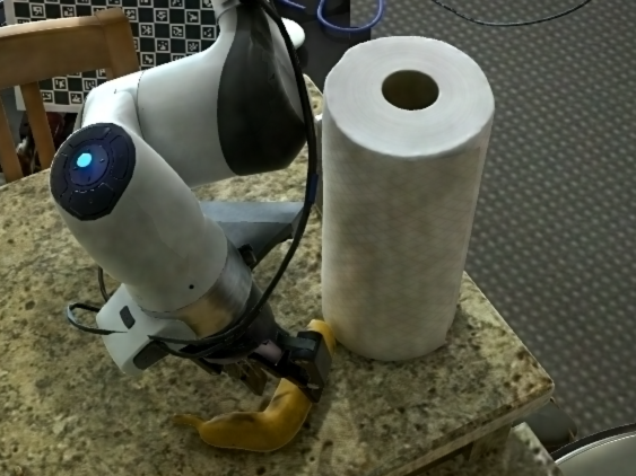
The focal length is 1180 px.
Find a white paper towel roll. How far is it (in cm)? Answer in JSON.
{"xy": [386, 99], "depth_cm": 97.0}
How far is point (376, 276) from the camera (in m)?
1.03
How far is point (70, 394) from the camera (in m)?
1.11
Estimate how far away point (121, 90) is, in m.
0.88
